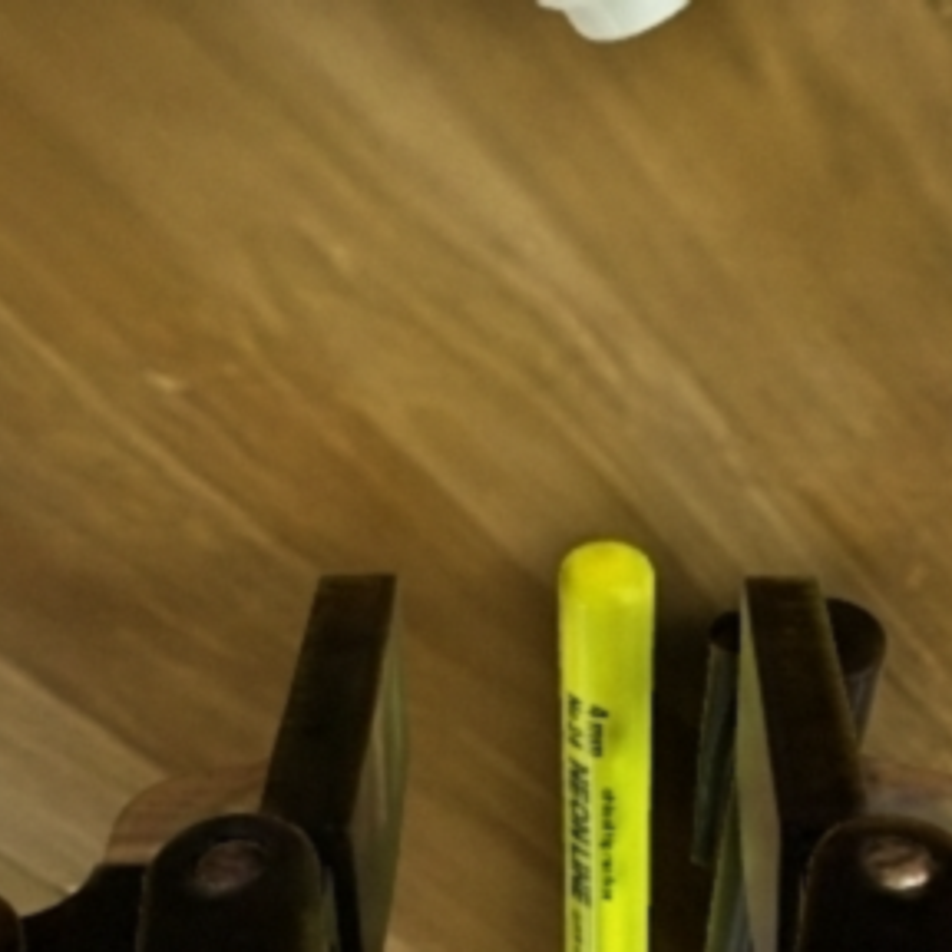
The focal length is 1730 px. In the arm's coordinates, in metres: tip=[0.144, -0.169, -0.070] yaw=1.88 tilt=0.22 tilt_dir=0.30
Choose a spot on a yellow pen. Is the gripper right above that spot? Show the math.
Yellow pen: at (613, 884)
Spot straight below the gripper: (575, 627)
Offset right in the image ≈ 0.004 m
Offset up in the image ≈ -0.040 m
Image right, in the arm's axes = (cos(yaw), sin(yaw)) = (cos(1.88), sin(1.88)) = (-0.304, 0.953)
Image up, in the arm's axes = (-sin(yaw), cos(yaw)) = (-0.953, -0.304)
Move = offset right · image right + offset up · image up = 0.004 · (-0.304, 0.953) + (-0.040) · (-0.953, -0.304) = (0.037, 0.016) m
Target = tip + move = (0.144, -0.169) + (0.037, 0.016) = (0.181, -0.153) m
Distance to move = √(0.037² + 0.016²) = 0.040 m
Lined up (within 0.02 m)? 0.040 ≥ 0.02, so no
